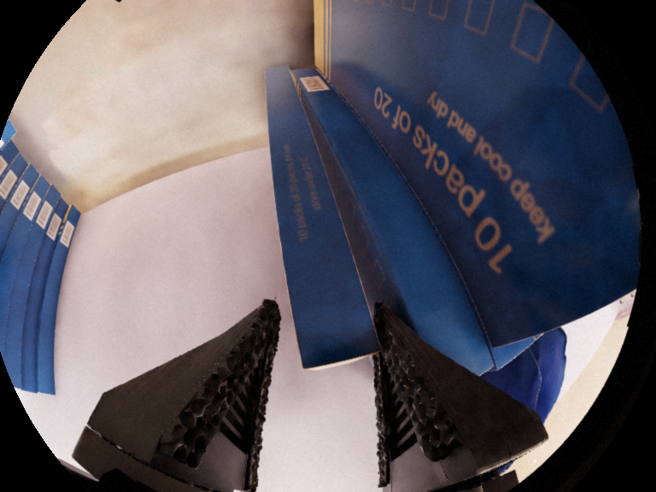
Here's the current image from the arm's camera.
Looking through the camera, the stacked carton @ column 61, row 213 is about 19.0 centimetres away.
Measured from the camera, the blue box @ column 498, row 357 is 6.7 centimetres away.
Of pixel column 320, row 257 and pixel column 136, row 217, the more distant from the viewpoint is pixel column 136, row 217.
The distance from the camera to pixel column 302, row 231 is 9.5 centimetres.
